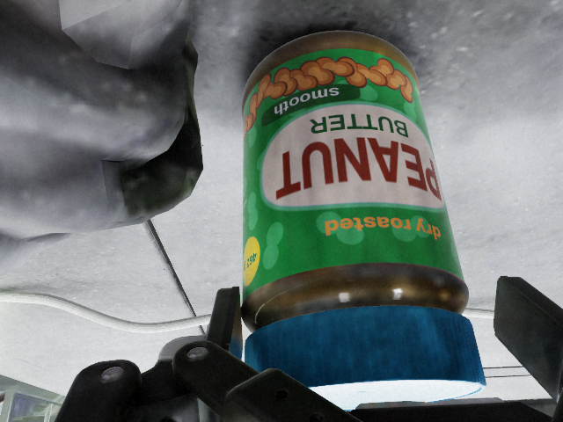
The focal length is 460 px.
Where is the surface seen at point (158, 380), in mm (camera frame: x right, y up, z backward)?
(-29, -40, -107)

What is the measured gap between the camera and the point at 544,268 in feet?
1.359

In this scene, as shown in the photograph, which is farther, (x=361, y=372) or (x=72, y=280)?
(x=72, y=280)

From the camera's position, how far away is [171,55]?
9.0 centimetres

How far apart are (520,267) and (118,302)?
0.381m

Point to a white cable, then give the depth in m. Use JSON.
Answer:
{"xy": [66, 305], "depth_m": 0.407}

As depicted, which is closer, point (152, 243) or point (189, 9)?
point (189, 9)

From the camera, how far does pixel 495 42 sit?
0.599 ft

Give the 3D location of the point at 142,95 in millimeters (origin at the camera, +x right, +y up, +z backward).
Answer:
(-23, 19, -76)

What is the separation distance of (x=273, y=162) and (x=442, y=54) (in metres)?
0.091

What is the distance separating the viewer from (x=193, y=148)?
0.523 ft

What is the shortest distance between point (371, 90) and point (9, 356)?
677mm

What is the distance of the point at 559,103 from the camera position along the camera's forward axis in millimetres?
216

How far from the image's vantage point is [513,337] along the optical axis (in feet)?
0.474

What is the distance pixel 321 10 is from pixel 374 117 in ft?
0.158

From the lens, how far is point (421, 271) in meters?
0.125

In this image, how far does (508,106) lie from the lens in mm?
217

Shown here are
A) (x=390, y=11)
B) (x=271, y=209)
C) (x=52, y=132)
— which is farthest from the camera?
(x=390, y=11)
